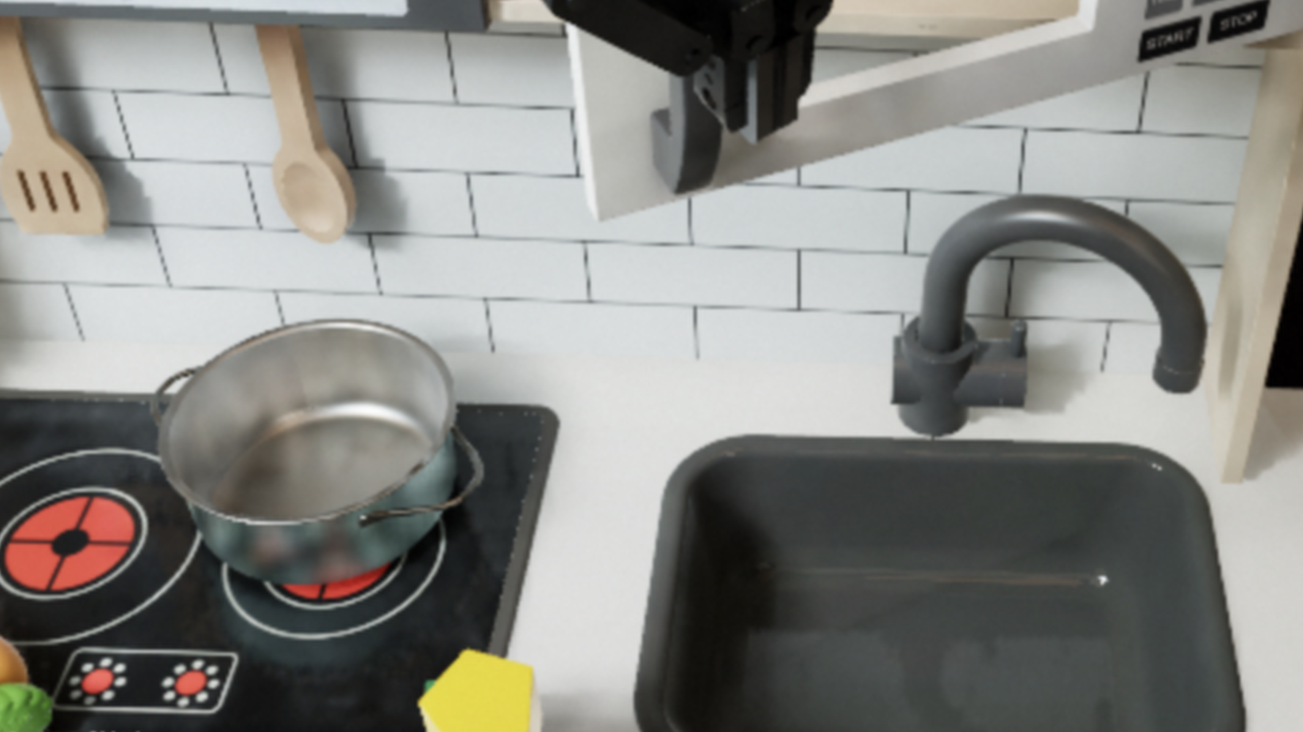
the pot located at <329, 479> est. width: 11.5 cm
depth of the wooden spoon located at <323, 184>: 76.5 cm
